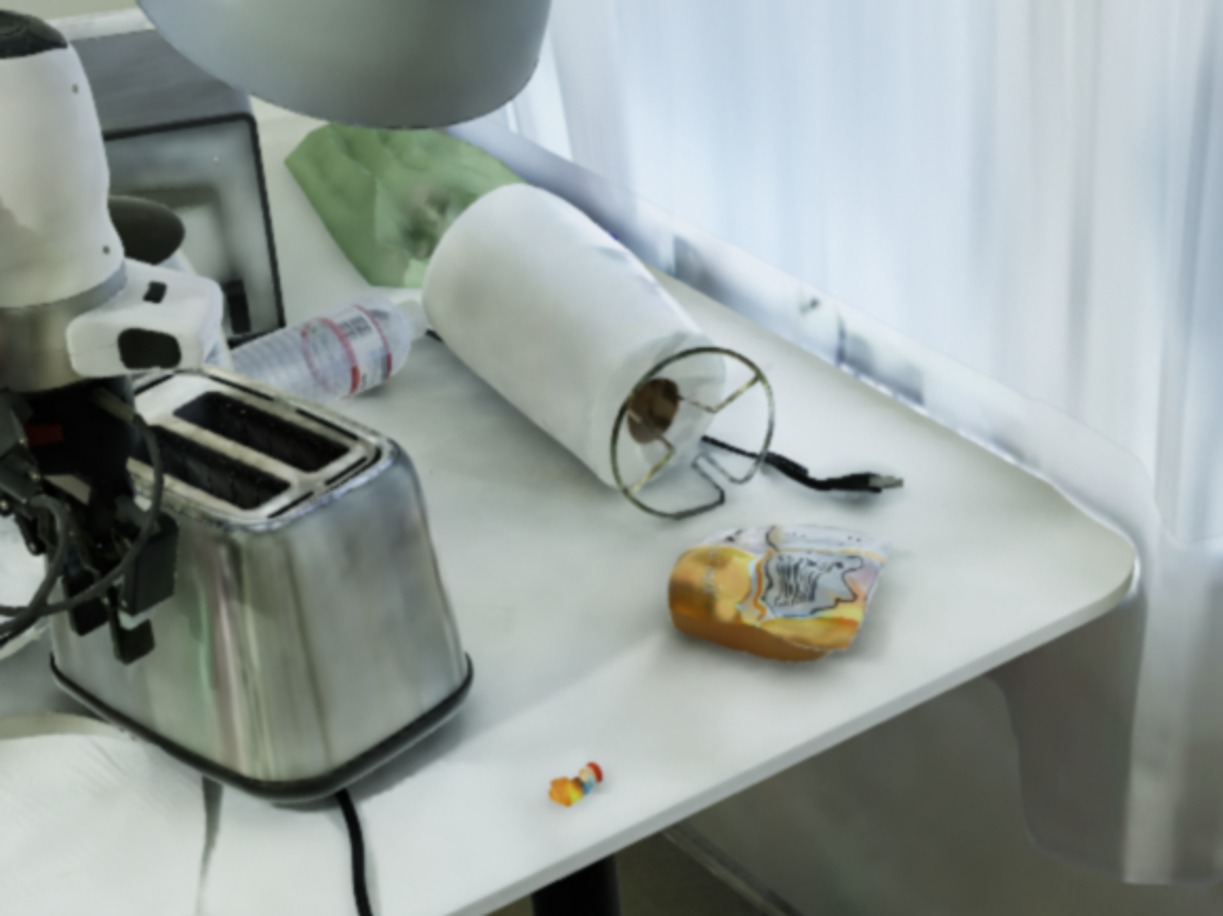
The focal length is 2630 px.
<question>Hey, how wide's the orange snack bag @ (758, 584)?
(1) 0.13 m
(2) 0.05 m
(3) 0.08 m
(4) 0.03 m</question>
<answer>1</answer>
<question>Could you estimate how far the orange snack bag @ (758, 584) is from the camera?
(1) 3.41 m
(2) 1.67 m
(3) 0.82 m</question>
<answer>2</answer>
